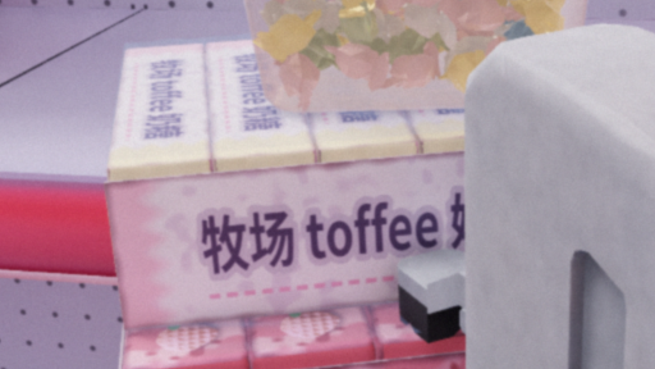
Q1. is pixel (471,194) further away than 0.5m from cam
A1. No.

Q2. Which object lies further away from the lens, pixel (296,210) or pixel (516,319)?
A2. Probably pixel (296,210).

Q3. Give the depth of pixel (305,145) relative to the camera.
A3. The camera is 0.309m from pixel (305,145).

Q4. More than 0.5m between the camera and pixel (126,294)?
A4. No.

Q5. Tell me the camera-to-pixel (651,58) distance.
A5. About 0.228m from the camera.

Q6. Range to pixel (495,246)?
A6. Estimated at 0.244m.

